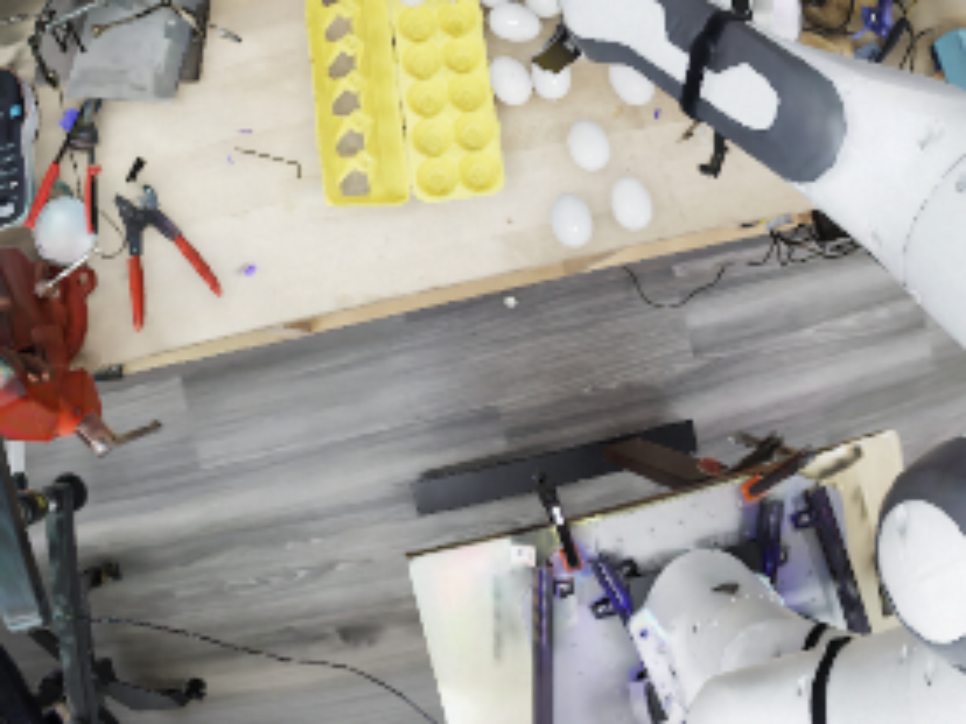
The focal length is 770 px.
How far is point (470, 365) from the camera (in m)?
1.802
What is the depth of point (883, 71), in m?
0.335
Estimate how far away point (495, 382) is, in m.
1.805
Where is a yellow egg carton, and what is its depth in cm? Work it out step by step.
Position in the image: (453, 159)
Edges: (311, 89), (489, 73)
Size in pixels = √((489 - 311)² + (89 - 73)²) = 179 px
Physical size ≈ 20.4 cm
Depth = focal length × physical size / size in pixels = 770 × 20.4 / 179 = 87.8 cm
